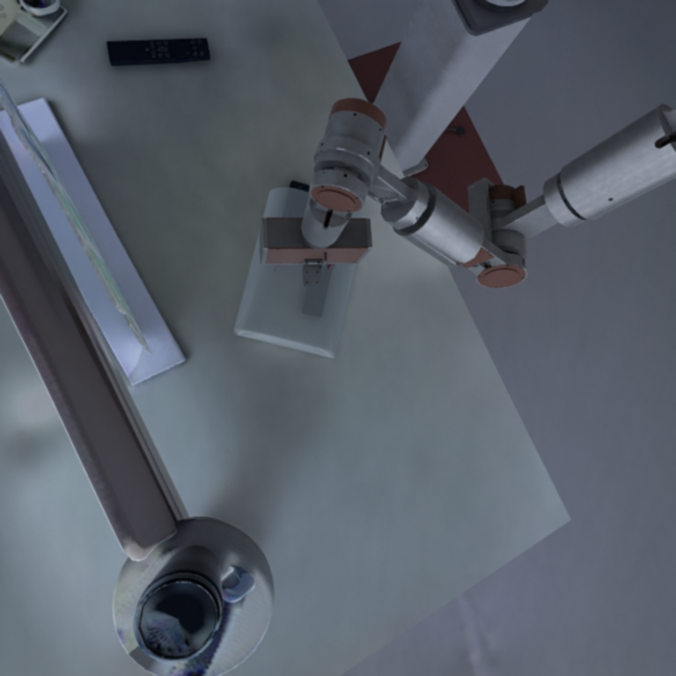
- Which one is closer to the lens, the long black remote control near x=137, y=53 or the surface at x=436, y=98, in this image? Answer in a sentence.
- When the long black remote control near x=137, y=53 and the surface at x=436, y=98 are compared by distance to the camera, the closer is the long black remote control near x=137, y=53.
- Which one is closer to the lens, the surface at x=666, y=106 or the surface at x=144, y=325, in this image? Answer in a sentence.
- When the surface at x=666, y=106 and the surface at x=144, y=325 are compared by distance to the camera, the closer is the surface at x=666, y=106.
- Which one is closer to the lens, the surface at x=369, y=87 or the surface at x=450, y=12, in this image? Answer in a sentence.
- When the surface at x=369, y=87 and the surface at x=450, y=12 are compared by distance to the camera, the closer is the surface at x=450, y=12.
